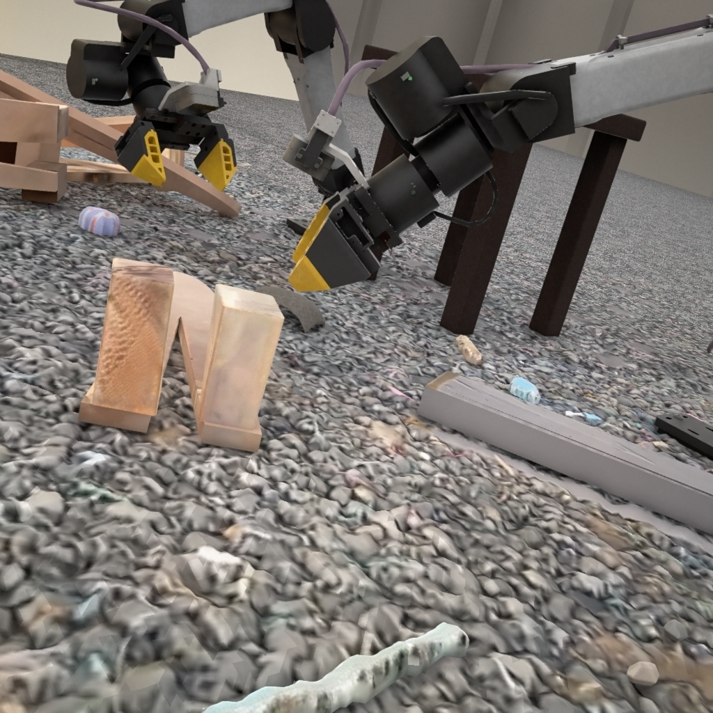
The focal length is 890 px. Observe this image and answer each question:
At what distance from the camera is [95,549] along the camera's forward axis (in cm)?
52.9

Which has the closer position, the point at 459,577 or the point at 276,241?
the point at 459,577

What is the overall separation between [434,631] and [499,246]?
744mm

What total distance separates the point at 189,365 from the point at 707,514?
480mm

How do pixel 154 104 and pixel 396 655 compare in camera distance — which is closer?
pixel 396 655

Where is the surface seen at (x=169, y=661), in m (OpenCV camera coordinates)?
(-0.096, 0.157, 0.457)

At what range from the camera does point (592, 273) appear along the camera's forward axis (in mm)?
2029

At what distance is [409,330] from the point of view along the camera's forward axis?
116.9cm

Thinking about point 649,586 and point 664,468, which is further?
point 664,468

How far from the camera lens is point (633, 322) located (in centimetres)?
161.5

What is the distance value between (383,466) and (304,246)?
244 millimetres

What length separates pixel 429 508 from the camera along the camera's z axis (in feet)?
2.277

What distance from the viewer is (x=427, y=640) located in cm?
50.2

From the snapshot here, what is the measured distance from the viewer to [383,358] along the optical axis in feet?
3.374

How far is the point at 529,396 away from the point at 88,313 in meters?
0.487

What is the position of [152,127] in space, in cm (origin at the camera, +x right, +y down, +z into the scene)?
(-25.3, -28.4, 110.8)

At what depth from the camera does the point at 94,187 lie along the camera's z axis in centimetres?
151.4
